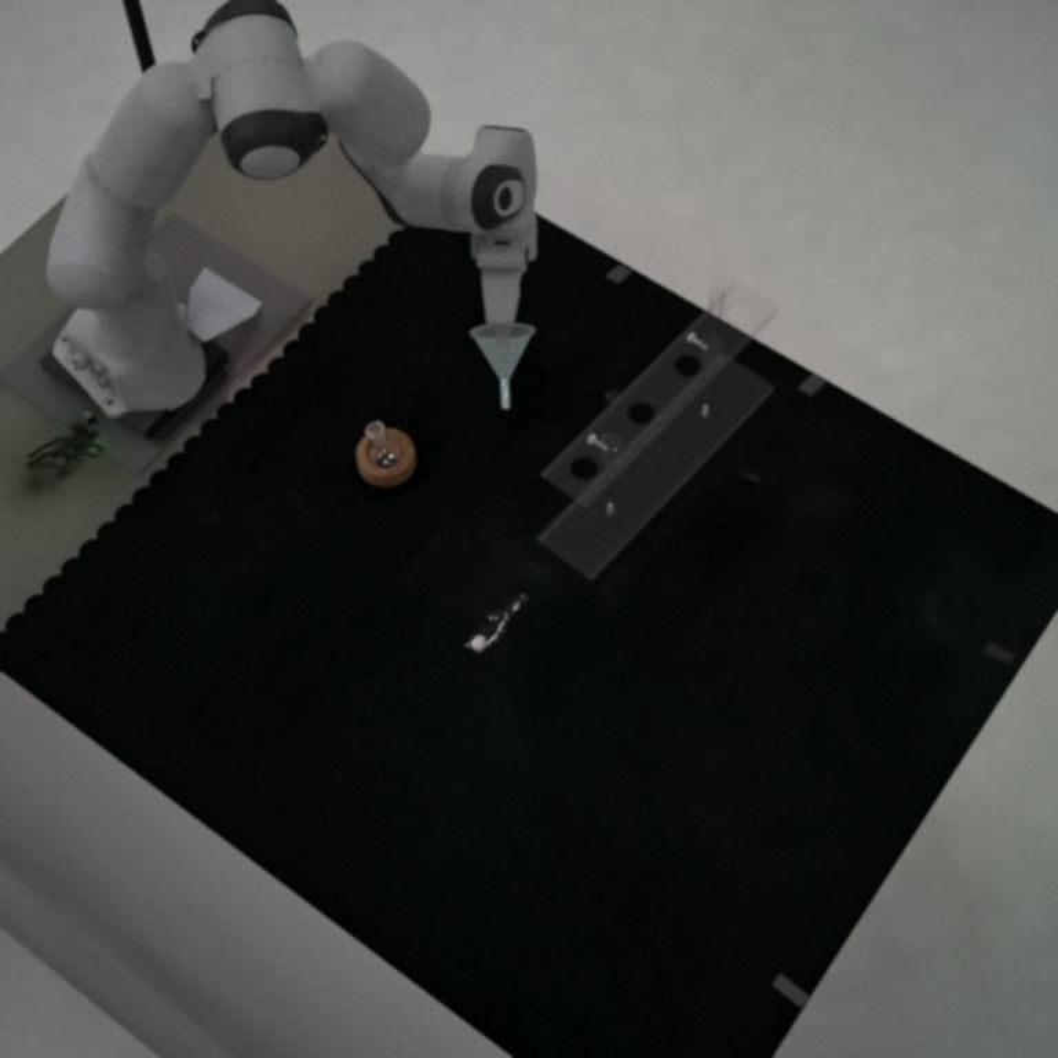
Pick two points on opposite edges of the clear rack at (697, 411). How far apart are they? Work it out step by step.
Real size ≈ 44.6 cm
Edges: (544, 545), (775, 304)
Apparent size = √((775 − 544)² + (545 − 304)²) = 334 px
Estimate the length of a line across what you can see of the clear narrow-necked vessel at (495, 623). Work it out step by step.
Real size ≈ 10.2 cm
Edges: (469, 650), (524, 595)
Apparent size = √((524 − 469)² + (650 − 595)²) = 78 px
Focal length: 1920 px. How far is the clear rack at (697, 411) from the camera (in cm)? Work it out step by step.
Depth = focal length × real size / apparent size = 1920 × 44.6 / 334 = 256.4 cm
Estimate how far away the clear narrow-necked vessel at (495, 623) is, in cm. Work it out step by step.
Depth = focal length × real size / apparent size = 1920 × 10.2 / 78 = 251.1 cm
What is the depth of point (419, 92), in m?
2.281
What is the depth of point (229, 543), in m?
2.601
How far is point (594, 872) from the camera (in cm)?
235.3
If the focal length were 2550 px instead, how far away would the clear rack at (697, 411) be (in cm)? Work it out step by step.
Depth = focal length × real size / apparent size = 2550 × 44.6 / 334 = 340.5 cm
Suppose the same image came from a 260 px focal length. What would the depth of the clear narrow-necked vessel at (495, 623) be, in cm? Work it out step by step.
Depth = focal length × real size / apparent size = 260 × 10.2 / 78 = 34.0 cm
